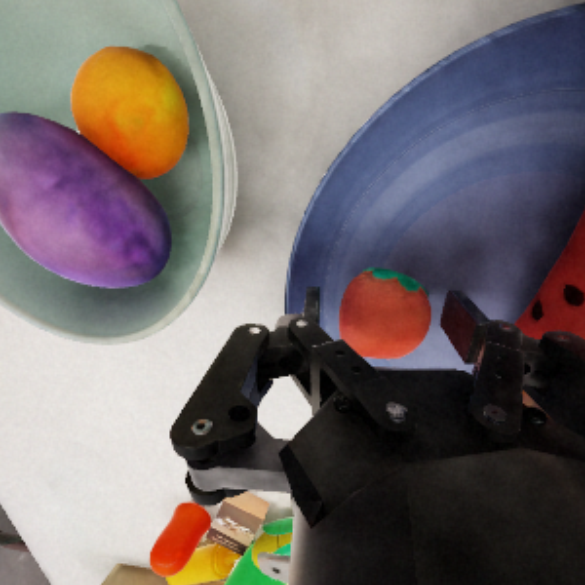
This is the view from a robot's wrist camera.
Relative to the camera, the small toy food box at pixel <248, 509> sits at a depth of 0.276 meters.
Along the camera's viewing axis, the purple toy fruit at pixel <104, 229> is 0.155 meters out.
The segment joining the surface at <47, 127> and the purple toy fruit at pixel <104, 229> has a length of 0.045 meters.
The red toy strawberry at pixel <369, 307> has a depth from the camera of 0.149 meters.
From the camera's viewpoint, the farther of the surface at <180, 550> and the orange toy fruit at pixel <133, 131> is the surface at <180, 550>.
